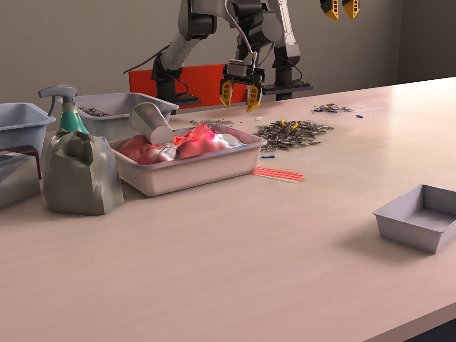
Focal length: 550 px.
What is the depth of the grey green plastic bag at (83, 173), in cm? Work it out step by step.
Real size: about 14.7 cm
Edge pixels: (82, 215), (84, 132)
Size in pixels = sqrt((84 - 82)^2 + (215 - 132)^2) = 83 px
Distance = focal length * real size / size in pixels = 550 * 14.7 / 83 = 97.4 cm
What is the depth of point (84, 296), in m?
0.726
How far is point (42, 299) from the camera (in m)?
0.718
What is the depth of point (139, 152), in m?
1.118
